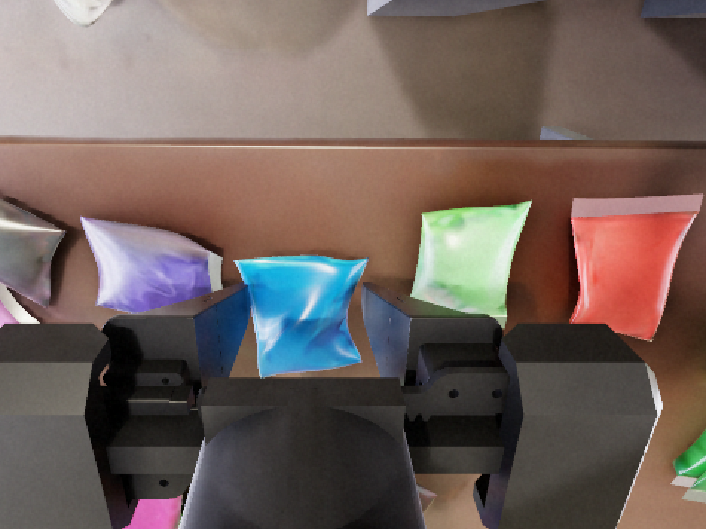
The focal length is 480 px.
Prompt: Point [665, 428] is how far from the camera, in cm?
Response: I'd say 30.8 cm.

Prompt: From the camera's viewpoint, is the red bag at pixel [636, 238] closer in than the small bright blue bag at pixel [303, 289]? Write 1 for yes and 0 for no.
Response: 0

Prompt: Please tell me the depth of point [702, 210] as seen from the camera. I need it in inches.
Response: About 9.7 in from the camera.

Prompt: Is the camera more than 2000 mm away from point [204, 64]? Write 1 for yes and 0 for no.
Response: 0

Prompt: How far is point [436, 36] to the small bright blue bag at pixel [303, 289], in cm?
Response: Approximately 71.2 cm.

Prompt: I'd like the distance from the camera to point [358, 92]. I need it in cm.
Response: I'd say 82.0 cm.

